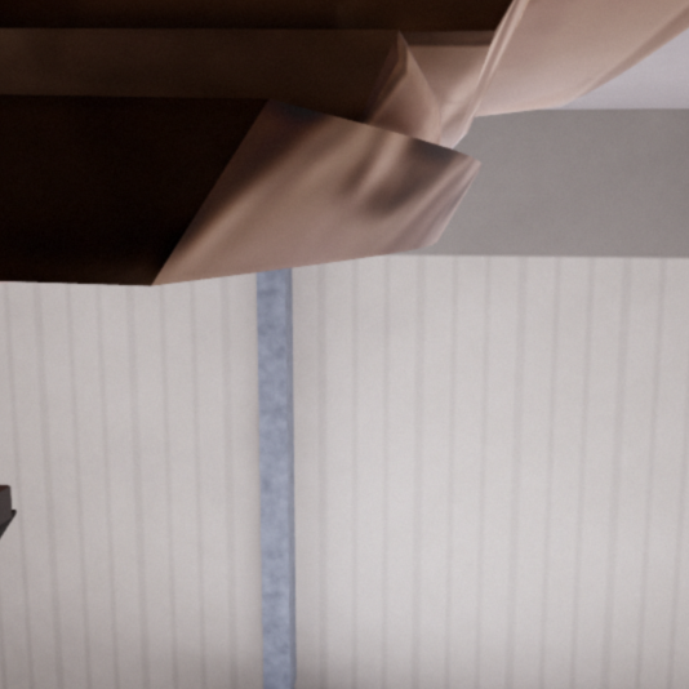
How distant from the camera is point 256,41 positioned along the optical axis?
16.3cm

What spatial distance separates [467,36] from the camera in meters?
0.166

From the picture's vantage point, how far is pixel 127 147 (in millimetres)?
82

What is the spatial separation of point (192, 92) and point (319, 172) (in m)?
0.078

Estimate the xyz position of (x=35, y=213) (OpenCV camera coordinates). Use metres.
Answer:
(-0.033, -0.014, 0.085)

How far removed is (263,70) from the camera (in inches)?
6.45

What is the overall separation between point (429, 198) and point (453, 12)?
0.140ft

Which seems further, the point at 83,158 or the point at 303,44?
the point at 303,44

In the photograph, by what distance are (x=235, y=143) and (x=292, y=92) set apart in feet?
0.292

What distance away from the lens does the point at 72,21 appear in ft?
0.590

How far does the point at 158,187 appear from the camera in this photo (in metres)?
0.083

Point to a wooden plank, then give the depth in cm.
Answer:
(267, 164), 8.8 cm

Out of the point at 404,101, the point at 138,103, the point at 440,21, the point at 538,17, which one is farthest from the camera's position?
the point at 538,17

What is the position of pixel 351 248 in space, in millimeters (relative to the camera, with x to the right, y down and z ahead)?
(1, -16, 128)

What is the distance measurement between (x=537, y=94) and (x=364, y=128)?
496mm

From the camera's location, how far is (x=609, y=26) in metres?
0.323

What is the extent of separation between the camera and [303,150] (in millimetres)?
93

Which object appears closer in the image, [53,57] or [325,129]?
[325,129]
